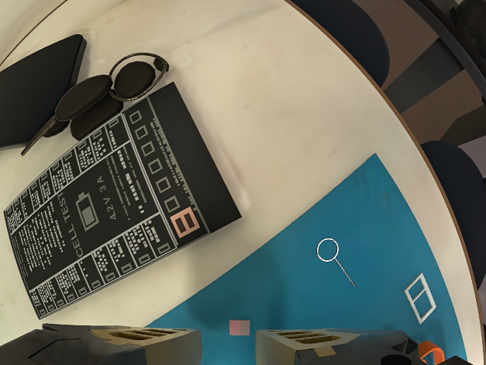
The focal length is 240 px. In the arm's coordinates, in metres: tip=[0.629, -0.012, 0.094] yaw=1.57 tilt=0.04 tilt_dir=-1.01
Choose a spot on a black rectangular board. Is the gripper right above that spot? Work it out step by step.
Black rectangular board: pixel (75, 206)
Spot straight below the gripper: (229, 334)
Offset right in the picture ≈ -0.080 m
Offset up in the picture ≈ 0.061 m
Picture right, in the arm's axes = (cos(yaw), sin(yaw)) = (cos(1.57), sin(1.57)) = (0.001, 1.000)
Picture up, in the arm's axes = (-sin(yaw), cos(yaw)) = (-1.000, 0.001)
Move = offset right * picture right + offset up * picture up = -0.080 * (0.001, 1.000) + 0.061 * (-1.000, 0.001) = (-0.061, -0.080) m
Goal = tip + move = (0.629, -0.012) + (-0.061, -0.080) = (0.568, -0.092) m
Length of the move = sqrt((-0.061)^2 + (-0.080)^2) = 0.101 m
Lined up (within 0.02 m)? 0.101 >= 0.02, so no
